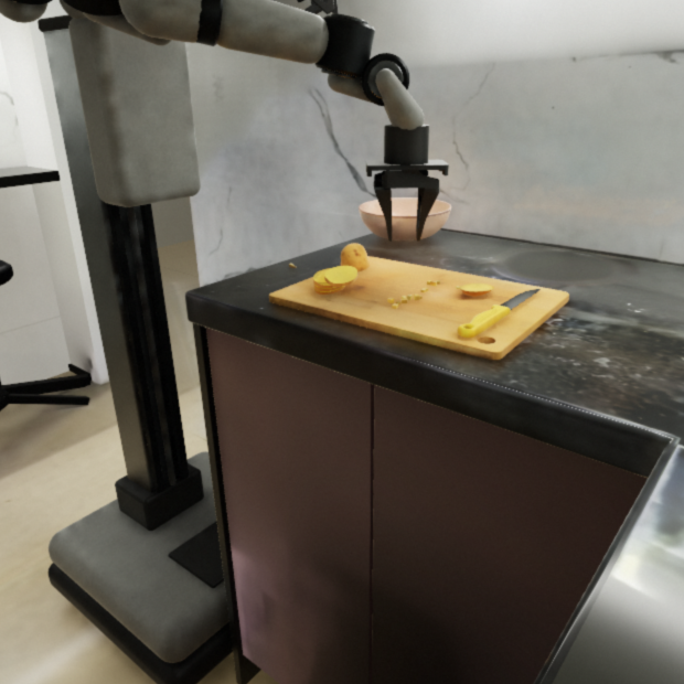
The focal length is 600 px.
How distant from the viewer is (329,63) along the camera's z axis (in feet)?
2.305

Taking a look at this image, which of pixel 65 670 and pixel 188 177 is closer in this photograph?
pixel 188 177

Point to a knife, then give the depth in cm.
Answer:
[505, 308], 70.5 cm

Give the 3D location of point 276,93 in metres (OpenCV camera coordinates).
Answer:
(-0.147, -0.557, 1.343)

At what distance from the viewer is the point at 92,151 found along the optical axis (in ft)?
3.261

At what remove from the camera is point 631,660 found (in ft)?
0.977

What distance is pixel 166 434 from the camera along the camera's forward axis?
1315 mm

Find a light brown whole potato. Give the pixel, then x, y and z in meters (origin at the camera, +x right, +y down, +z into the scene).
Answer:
[357,255], at (0.024, -0.128, 0.882)

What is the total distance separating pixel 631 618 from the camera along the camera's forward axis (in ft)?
1.053

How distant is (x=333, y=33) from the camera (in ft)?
2.267

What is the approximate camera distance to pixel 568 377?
584mm

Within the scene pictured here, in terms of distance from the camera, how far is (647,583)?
1.127 ft

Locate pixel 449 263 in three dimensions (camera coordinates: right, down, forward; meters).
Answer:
(0.174, -0.127, 0.963)

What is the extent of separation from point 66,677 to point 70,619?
0.515 feet

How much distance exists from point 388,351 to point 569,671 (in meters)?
0.392

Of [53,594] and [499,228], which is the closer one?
[499,228]

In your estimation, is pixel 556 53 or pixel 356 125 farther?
pixel 356 125

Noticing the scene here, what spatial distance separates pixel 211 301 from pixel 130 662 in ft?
2.942

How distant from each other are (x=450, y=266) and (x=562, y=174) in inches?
10.28
